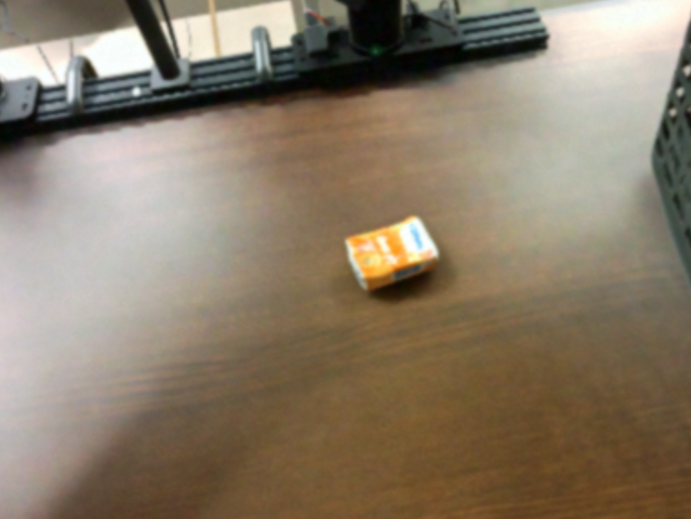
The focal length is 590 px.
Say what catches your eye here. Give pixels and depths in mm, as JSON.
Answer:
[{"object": "orange tissue pack", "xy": [382, 264], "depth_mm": 528}]

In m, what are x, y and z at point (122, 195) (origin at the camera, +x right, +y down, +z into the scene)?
(-0.237, -0.068, 0.645)

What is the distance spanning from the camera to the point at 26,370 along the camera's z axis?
1.784 feet

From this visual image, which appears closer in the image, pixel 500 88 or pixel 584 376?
pixel 584 376

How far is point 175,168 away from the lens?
25.91 inches

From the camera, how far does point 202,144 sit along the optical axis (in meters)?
0.673

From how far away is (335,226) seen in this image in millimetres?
592

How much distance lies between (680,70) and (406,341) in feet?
1.062

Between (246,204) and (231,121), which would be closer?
(246,204)

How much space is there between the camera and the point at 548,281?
0.532 meters

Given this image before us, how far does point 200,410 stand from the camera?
504 millimetres

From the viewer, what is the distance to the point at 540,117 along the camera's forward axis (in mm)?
642

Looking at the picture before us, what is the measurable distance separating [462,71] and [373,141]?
0.150 m

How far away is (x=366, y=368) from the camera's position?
0.507 m

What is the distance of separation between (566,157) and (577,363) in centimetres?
23.3

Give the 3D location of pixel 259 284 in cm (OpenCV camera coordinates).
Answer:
(-8.2, 2.4, 56.5)

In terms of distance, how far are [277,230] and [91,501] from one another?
283 millimetres

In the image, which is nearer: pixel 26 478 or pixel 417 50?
pixel 26 478
